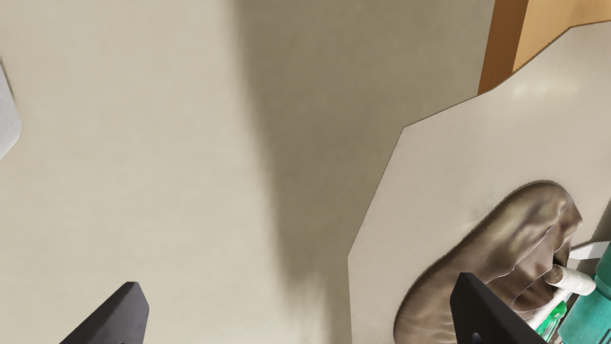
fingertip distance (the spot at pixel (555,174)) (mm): 328
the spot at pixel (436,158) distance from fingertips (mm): 230
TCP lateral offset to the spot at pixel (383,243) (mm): 76 to the right
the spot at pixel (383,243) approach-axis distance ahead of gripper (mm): 171
